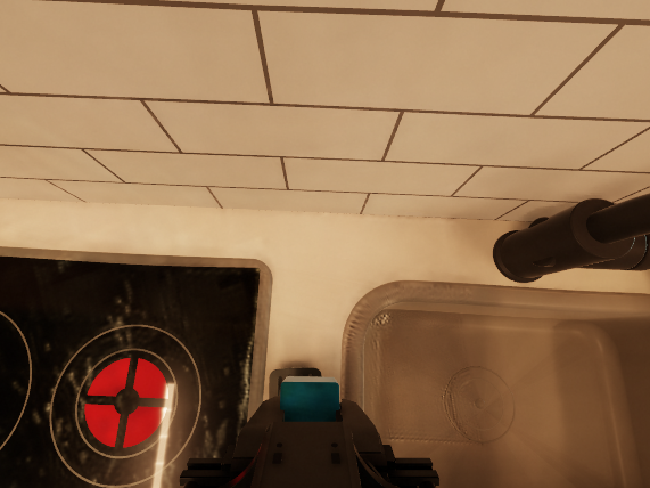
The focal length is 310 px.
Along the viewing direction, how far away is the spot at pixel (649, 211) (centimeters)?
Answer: It's roughly 13.1 cm from the lens.
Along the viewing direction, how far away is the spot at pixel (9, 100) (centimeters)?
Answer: It's roughly 12.0 cm from the lens.
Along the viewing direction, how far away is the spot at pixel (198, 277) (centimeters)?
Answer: It's roughly 20.6 cm from the lens.
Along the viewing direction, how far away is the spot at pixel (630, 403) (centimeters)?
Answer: It's roughly 25.1 cm from the lens.
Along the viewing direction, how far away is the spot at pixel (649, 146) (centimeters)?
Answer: It's roughly 13.9 cm from the lens.
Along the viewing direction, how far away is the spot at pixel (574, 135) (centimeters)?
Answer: It's roughly 13.3 cm from the lens.
